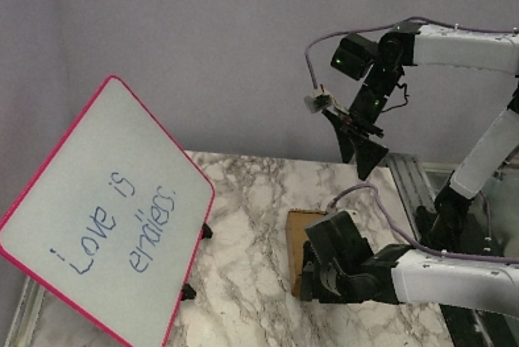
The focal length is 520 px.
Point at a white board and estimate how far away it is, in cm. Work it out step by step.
Location: (116, 165)
Edges: (47, 157), (192, 263)
Apparent size = sqrt((192 - 47)**2 + (263 - 157)**2) = 180 px
True size ~ 29.9 cm
Depth = focal length * true size / apparent size = 520 * 29.9 / 180 = 86.4 cm
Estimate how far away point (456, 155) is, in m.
1.379
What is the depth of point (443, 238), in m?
1.083
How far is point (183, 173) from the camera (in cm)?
99.6
